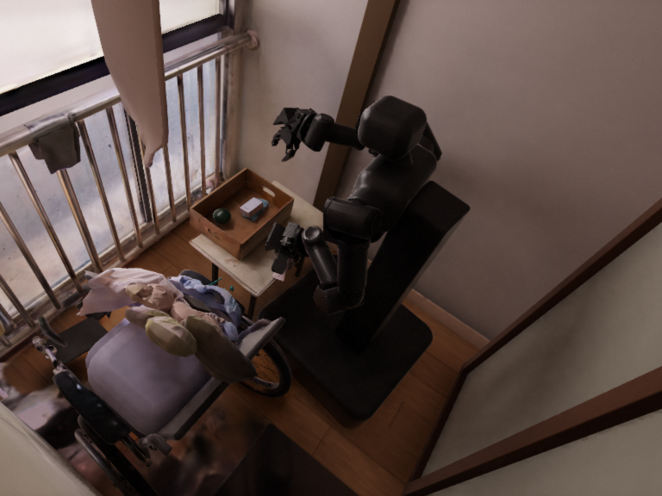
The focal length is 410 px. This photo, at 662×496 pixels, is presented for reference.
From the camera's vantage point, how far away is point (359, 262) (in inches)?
44.91

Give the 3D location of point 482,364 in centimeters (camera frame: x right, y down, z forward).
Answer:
(67.4, 52.7, 193.0)

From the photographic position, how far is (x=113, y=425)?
1.046m

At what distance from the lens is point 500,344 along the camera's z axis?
5.969ft

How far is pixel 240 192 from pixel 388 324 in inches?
35.07

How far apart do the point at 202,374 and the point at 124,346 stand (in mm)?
230

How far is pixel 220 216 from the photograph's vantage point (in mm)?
1673

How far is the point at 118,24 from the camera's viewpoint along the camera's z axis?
0.827 metres

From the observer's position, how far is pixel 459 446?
1527 millimetres

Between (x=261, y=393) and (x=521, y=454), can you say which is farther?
(x=261, y=393)

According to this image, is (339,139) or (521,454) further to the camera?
(339,139)

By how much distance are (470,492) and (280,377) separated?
70.8 cm

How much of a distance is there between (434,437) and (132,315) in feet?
4.628

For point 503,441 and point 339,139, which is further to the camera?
point 339,139

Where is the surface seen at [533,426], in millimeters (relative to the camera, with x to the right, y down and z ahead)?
(489, 435, 1051)

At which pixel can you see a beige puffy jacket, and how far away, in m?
(161, 293), 1.104 m

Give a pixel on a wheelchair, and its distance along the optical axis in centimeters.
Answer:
[101, 426], 103.6 centimeters

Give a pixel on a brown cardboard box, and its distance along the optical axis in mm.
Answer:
(232, 239), 1565 mm

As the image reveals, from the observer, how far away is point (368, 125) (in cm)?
110.5

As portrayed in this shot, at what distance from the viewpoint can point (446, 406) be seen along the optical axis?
6.307 ft
